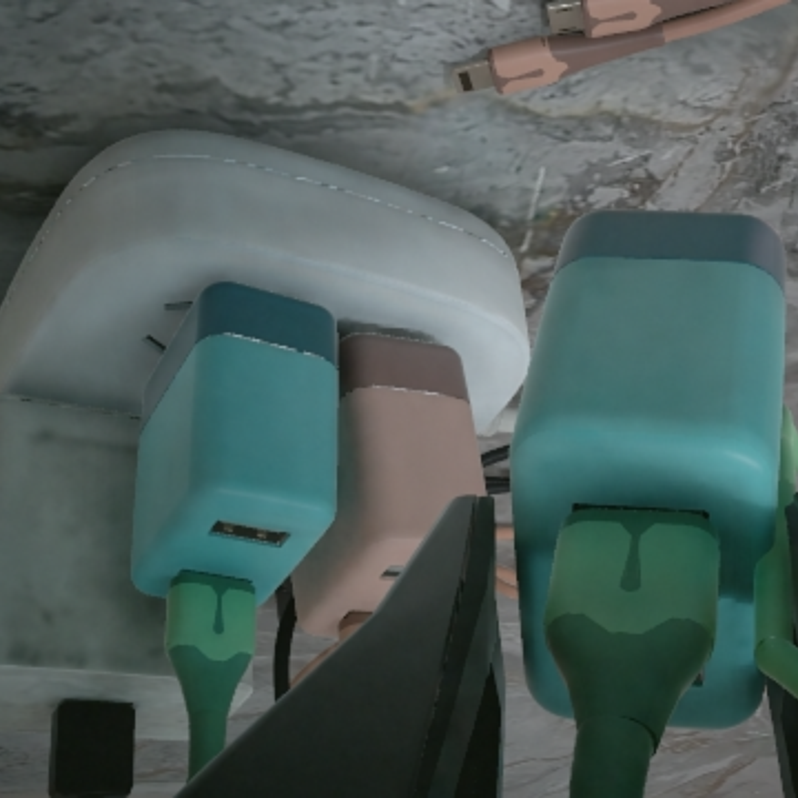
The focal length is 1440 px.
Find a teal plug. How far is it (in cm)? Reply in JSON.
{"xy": [260, 437], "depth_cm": 24.4}
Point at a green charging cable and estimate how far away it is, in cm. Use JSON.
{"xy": [776, 564], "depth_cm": 13.7}
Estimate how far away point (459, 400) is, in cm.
27.4
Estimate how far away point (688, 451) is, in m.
0.133
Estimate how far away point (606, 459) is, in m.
0.134
